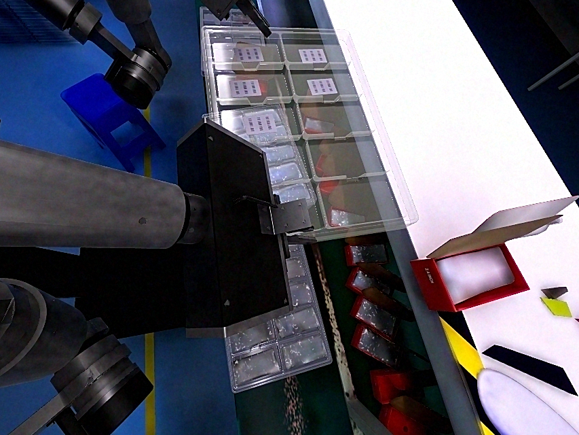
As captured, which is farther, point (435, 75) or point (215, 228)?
point (435, 75)

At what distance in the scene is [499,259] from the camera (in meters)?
0.36

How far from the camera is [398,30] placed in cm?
56.7

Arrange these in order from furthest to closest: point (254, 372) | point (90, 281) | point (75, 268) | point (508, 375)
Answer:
point (90, 281)
point (75, 268)
point (254, 372)
point (508, 375)

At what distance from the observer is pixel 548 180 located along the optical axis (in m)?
0.50

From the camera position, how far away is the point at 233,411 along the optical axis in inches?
44.66

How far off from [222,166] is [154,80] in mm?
380

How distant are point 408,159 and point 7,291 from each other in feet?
1.73

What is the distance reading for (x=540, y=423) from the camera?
0.32 metres

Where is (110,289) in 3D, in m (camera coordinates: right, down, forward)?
(-0.768, 0.308, 0.854)

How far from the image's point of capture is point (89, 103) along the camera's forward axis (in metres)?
1.05

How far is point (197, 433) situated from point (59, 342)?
4.658 feet

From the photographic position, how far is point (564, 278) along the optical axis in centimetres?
42.4

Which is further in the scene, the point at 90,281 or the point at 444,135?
the point at 90,281

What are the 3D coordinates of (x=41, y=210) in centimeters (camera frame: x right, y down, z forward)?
(-9.8, -0.3, 7.7)

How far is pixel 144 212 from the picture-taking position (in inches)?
4.24

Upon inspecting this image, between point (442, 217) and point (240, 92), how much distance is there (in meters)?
0.42
